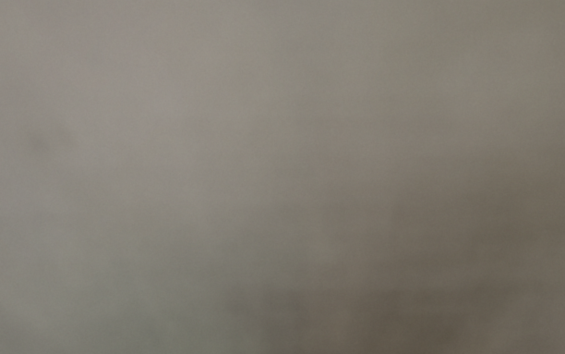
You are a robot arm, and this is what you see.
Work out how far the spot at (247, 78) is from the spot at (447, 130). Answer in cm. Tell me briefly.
About 3.9 cm apart.
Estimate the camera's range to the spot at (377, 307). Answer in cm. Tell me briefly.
12.0 cm, roughly.
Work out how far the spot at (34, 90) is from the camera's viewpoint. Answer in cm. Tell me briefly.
Around 8.8 cm.
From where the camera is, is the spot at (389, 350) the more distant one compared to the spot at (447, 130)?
Yes.
